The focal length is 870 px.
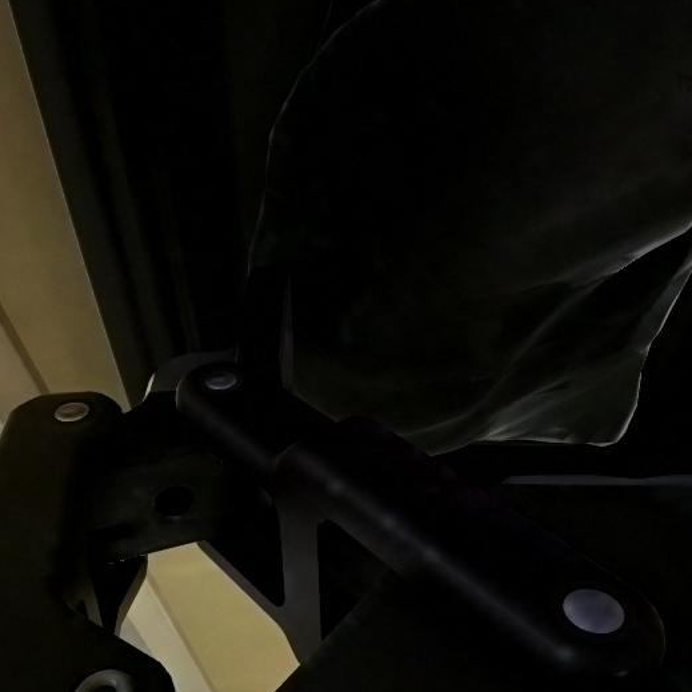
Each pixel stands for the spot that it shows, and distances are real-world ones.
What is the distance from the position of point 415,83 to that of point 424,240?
2.4cm

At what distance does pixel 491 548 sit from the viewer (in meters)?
0.079

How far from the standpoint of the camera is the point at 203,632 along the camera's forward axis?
396mm

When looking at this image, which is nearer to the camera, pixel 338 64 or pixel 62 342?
pixel 338 64

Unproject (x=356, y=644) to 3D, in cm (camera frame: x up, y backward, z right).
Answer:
(-2.7, -7.8, 0.1)

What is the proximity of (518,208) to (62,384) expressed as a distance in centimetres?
17.7

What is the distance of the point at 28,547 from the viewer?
0.284 ft

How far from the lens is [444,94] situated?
11.5 centimetres

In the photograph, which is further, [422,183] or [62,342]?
[62,342]

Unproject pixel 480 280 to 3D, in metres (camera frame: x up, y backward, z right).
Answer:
(0.010, -0.137, 0.021)

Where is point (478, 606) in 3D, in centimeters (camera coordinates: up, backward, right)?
(-2.2, -7.5, 1.1)

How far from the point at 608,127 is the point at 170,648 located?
0.354 m

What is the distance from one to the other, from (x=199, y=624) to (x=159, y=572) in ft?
0.167

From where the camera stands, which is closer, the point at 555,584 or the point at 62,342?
the point at 555,584

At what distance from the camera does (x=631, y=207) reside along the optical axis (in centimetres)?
12.8

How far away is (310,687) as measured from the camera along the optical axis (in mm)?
74

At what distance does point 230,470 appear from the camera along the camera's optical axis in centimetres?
11.3

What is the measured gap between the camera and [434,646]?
7.7 centimetres

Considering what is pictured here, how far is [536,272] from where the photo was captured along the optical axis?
138 millimetres

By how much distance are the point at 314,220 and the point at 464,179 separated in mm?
31

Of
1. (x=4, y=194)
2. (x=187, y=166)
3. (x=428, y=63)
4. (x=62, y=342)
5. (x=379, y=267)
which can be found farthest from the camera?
(x=62, y=342)

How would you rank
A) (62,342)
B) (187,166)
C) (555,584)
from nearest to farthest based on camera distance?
(555,584), (187,166), (62,342)
